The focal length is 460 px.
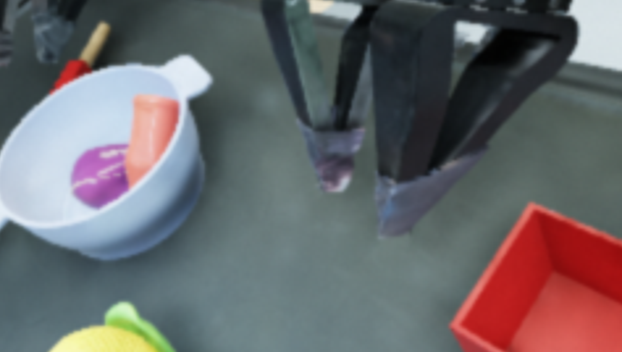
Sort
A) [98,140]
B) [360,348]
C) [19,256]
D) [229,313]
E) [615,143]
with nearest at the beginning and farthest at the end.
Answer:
1. [360,348]
2. [229,313]
3. [615,143]
4. [19,256]
5. [98,140]

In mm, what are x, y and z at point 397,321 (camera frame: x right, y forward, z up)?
(38, 214, -69)

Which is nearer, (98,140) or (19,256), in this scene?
(19,256)

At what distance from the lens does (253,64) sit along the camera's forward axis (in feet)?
1.143

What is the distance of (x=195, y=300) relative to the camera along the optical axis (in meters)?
0.238

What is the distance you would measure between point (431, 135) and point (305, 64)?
61 mm

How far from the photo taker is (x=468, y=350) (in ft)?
0.572

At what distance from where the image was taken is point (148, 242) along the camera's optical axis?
0.259 m

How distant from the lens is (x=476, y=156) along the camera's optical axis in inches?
5.69

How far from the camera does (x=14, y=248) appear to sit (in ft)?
0.925

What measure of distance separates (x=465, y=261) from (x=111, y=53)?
0.340 meters

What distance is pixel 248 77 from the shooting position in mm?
340

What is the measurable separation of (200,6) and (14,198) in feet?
0.795

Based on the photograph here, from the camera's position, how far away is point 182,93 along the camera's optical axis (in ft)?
0.845

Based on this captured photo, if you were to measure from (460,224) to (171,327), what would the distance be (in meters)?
0.158

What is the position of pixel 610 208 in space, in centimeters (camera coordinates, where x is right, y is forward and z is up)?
(13.9, 23.1, -1.7)
